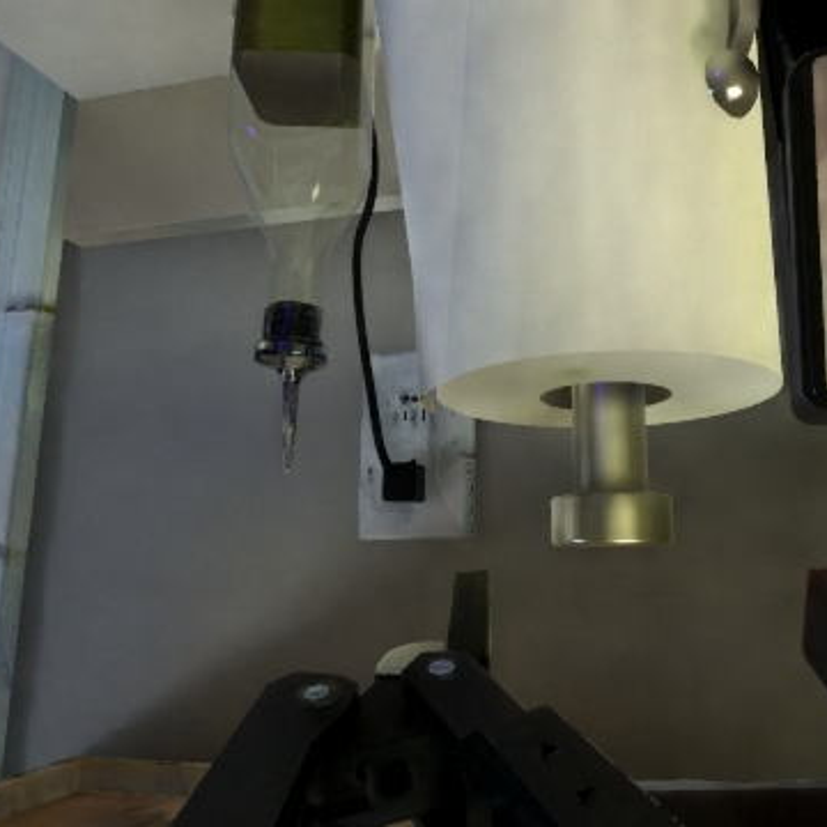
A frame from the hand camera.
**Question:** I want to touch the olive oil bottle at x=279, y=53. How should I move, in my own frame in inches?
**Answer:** For the tool tip to get to the olive oil bottle at x=279, y=53, move it 5.0 inches left, 6.3 inches up and 7.5 inches forward.

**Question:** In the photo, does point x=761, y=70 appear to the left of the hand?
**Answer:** no

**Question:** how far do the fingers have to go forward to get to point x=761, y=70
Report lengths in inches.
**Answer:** The forward distance from the fingertips along the gripper's pointing direction to point x=761, y=70 is 13.9 inches.

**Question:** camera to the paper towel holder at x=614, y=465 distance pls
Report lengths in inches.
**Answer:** The paper towel holder at x=614, y=465 appears at a camera distance of 8.3 inches.

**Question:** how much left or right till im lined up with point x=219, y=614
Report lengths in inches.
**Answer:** Lining my fingers up with point x=219, y=614 takes a sideways move of 8.7 inches left.

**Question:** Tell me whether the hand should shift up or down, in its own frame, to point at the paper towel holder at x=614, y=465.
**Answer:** To aim directly at the paper towel holder at x=614, y=465, the end effector must shift, in its own frame, up.

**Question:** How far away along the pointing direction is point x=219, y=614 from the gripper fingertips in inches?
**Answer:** Along the tool axis, point x=219, y=614 sits beyond the tool tip by 11.8 inches.

